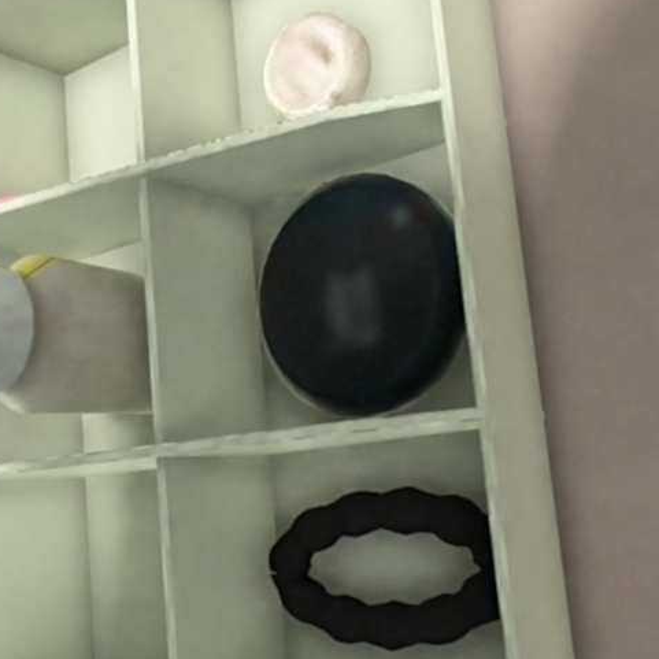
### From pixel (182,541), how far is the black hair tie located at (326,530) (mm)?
Roughly 38mm in a straight line.

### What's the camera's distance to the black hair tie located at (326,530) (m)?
Approximately 0.269m.

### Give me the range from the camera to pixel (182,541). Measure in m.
Maybe 0.261m.

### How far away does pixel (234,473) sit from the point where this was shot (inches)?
It's about 11.1in away.

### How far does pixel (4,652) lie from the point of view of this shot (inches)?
It's roughly 12.0in from the lens.

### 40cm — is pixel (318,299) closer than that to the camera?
yes

